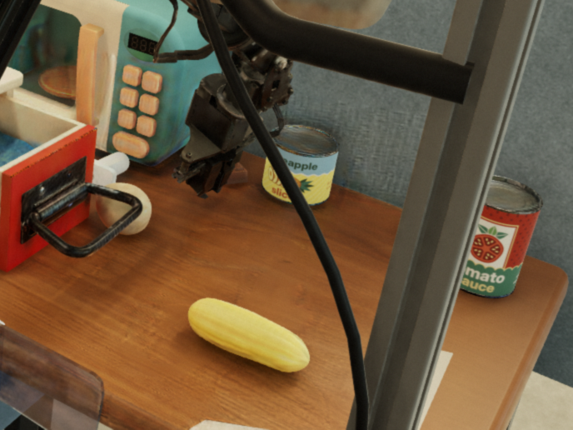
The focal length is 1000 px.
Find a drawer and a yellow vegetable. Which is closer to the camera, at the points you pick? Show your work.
Drawer: pixel (20, 210), depth ≈ 74.7 cm
Yellow vegetable: pixel (288, 354), depth ≈ 67.5 cm
Comparison: 67.5 < 74.7
Closer to the camera: yellow vegetable
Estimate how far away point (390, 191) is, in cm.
94.0
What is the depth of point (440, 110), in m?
0.28
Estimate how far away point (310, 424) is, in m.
0.65
